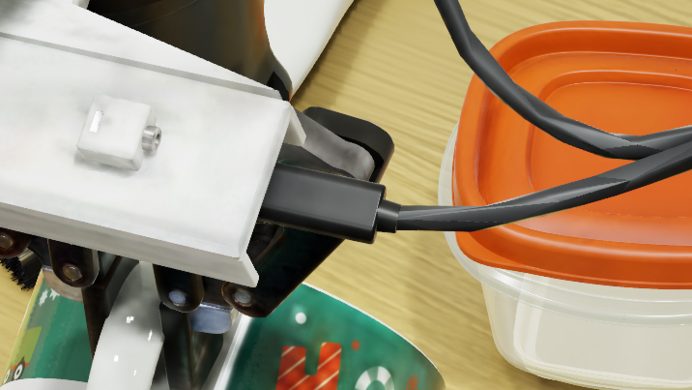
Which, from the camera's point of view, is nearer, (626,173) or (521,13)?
(626,173)

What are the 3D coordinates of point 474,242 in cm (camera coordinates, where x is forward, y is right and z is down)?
(119.0, 4.0, 1.5)

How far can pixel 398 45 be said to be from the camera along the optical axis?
1374 mm

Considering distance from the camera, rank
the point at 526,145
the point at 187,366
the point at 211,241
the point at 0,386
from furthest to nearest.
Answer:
the point at 526,145
the point at 0,386
the point at 187,366
the point at 211,241

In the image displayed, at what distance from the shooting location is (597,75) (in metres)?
1.240

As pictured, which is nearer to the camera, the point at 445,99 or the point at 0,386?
the point at 0,386

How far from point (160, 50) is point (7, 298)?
466 millimetres

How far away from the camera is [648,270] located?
117.3cm

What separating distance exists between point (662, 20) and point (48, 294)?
0.397 metres

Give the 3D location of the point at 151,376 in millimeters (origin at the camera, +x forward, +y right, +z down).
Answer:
(981, -50, 47)

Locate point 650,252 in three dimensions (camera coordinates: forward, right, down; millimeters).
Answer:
(1171, 93, 17)

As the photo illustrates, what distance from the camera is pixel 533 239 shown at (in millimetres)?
1176

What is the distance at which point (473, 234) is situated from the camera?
1191mm

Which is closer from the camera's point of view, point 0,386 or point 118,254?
point 118,254

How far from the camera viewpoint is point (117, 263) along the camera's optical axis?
985 millimetres

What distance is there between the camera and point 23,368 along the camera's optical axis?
3.423 ft

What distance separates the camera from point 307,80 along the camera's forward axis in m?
1.360

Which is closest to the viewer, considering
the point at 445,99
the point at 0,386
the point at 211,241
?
the point at 211,241

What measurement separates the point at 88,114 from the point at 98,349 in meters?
0.184

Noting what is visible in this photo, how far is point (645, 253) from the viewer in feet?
3.842

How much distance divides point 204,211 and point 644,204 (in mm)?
411

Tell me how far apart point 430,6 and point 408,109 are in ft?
0.188

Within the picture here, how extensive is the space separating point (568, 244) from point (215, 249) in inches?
15.14
